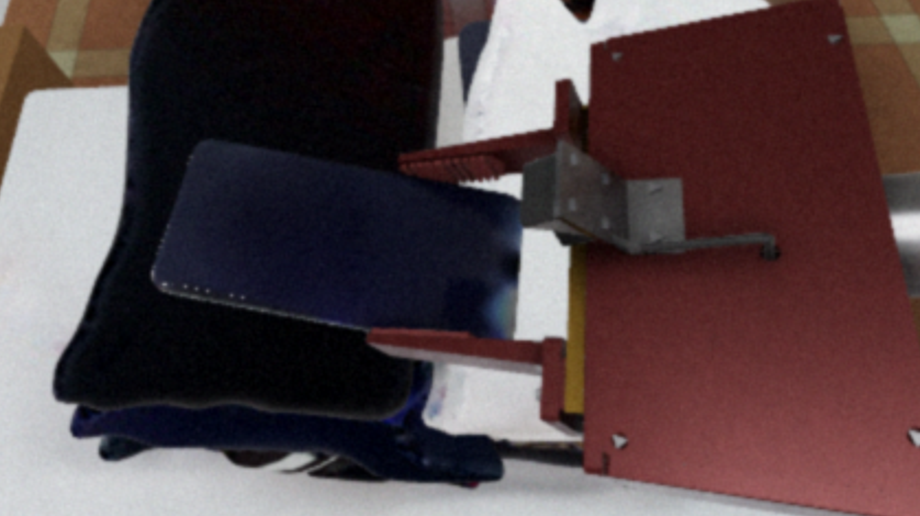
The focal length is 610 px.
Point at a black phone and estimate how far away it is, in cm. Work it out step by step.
Pixel: (319, 207)
Edge pixels: (171, 212), (519, 277)
Span in the image = sqrt((519 - 171)**2 + (277 - 212)**2) = 354 px
Actual span ~ 15.7 cm
Distance = focal length * actual span / span in the image = 610 * 15.7 / 354 = 27.1 cm
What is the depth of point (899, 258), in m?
0.166
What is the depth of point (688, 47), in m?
0.227
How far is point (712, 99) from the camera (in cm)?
21.3
